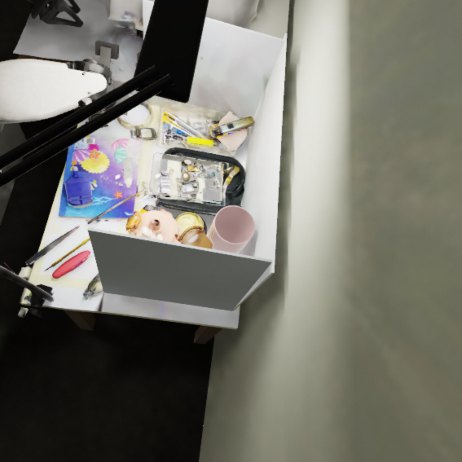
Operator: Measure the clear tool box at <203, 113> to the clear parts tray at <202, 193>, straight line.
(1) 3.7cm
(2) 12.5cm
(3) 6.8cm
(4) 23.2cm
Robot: 4
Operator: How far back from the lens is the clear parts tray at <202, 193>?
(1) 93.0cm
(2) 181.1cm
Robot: 1
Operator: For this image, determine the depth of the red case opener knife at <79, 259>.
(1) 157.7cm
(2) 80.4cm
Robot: 2
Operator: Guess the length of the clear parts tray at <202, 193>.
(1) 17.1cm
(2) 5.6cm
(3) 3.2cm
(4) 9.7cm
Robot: 1
